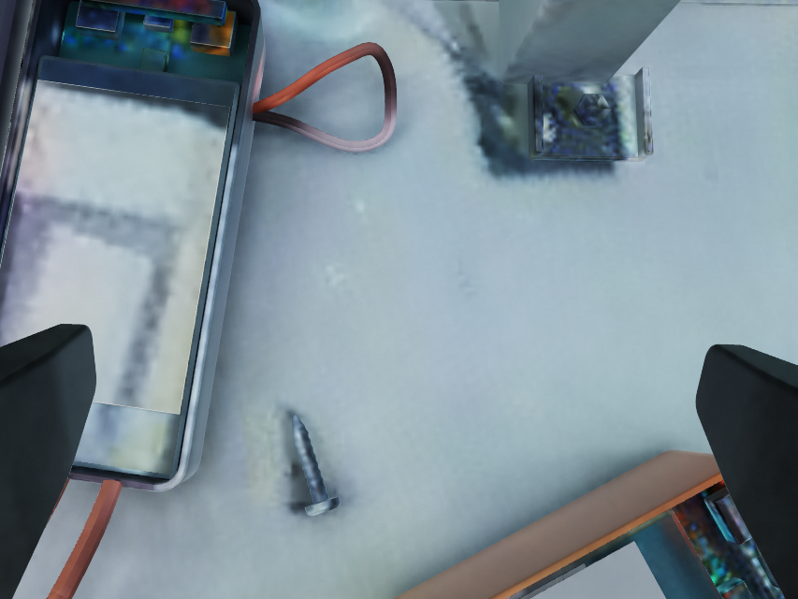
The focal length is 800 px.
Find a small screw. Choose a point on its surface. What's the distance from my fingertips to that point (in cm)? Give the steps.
Where the fingertips would meet: at (394, 370), depth ≈ 11.4 cm
Small screw: at (303, 447), depth ≈ 24.5 cm
Ahead = object depth - fingertip depth = 24.5 - 11.4 = 13.1 cm
Right of the fingertips ≈ -1.6 cm
Down from the fingertips ≈ 3.5 cm
Distance = sqrt(ahead^2 + right^2 + down^2) = sqrt(13.1^2 + (-1.6)^2 + 3.5^2) = 13.7 cm
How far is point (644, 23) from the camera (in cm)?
22.5
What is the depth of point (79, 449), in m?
0.223
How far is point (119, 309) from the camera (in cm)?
22.7
